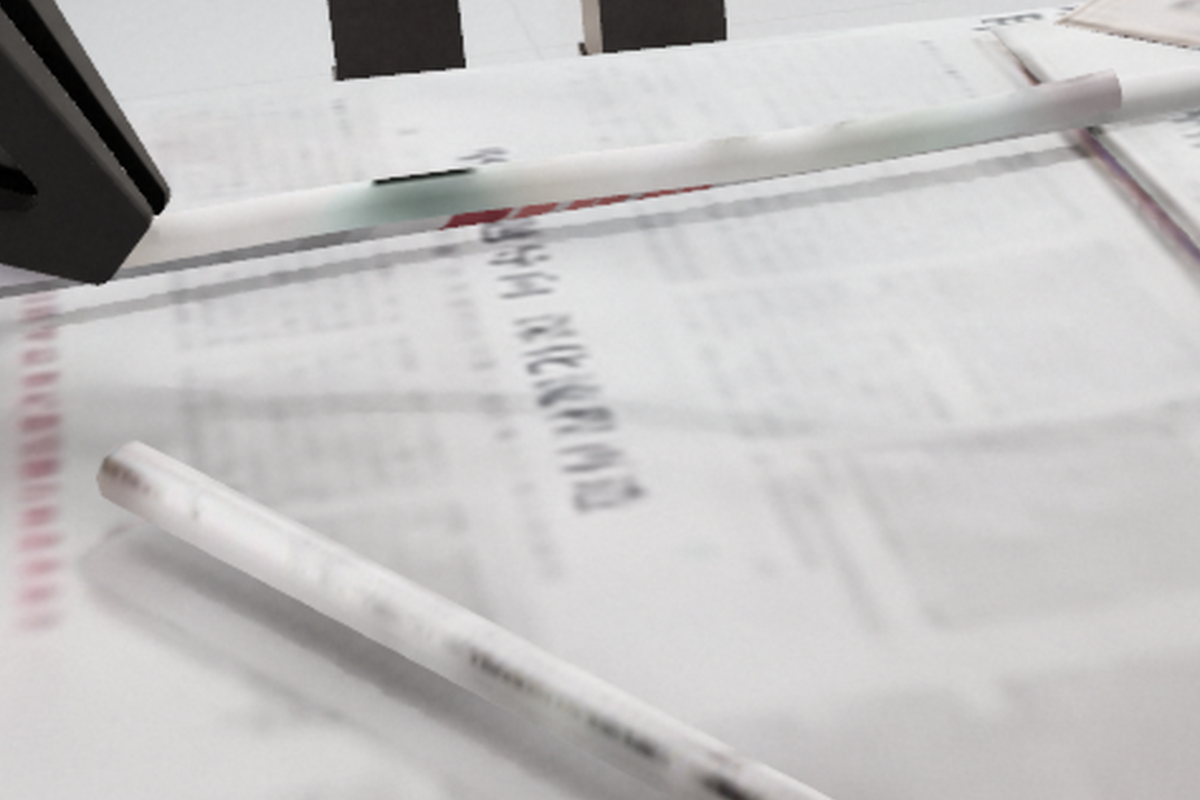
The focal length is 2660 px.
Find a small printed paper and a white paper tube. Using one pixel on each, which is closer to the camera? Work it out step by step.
Small printed paper: at (1137, 3), depth: about 53.7 cm
White paper tube: at (264, 229), depth: about 38.5 cm
Comparison: 38.5 < 53.7
Answer: white paper tube
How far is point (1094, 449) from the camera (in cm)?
37.9
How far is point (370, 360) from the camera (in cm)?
40.8
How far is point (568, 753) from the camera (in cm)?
31.0
